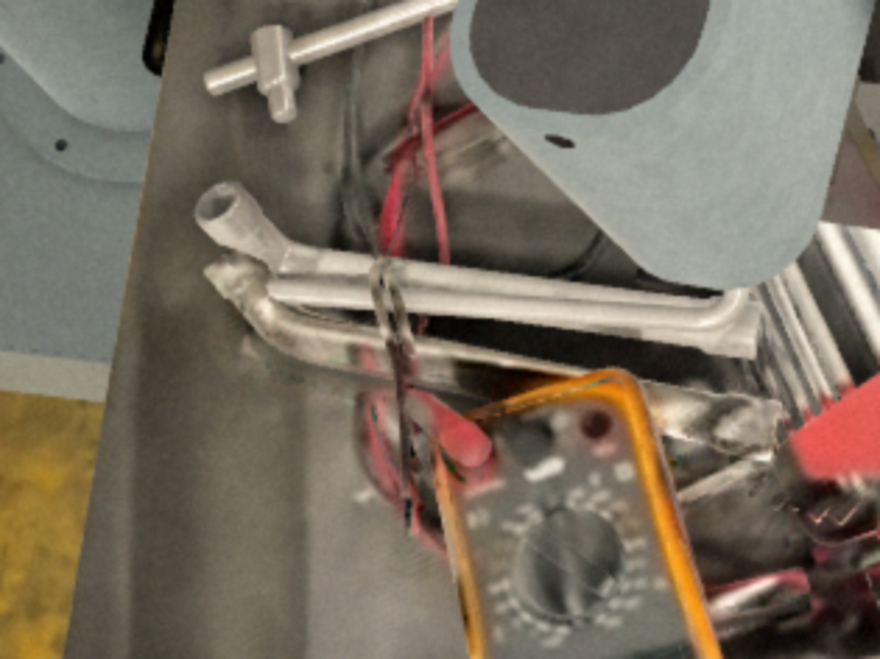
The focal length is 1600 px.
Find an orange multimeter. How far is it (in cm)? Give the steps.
Position in the image: (629, 652)
Edge pixels: (469, 658), (703, 593)
Size in the image = sqrt((703 - 469)**2 + (658 - 593)**2) = 243 px
True size ~ 7.1 cm
Distance from the camera = focal length * true size / size in the image = 1600 * 7.1 / 243 = 46.7 cm
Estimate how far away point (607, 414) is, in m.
0.49
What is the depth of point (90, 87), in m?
1.03
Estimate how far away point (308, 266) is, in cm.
53.3
